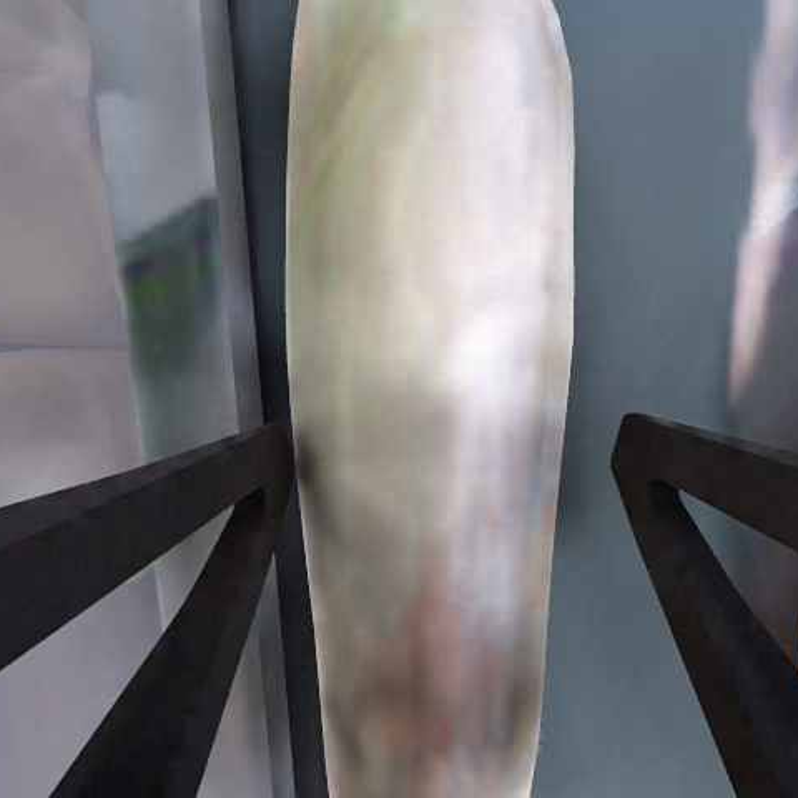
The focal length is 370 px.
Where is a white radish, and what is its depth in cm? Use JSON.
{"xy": [469, 386], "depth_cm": 6.2}
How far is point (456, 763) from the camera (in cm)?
6.6
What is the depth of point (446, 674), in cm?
6.6
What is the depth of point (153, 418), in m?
0.096
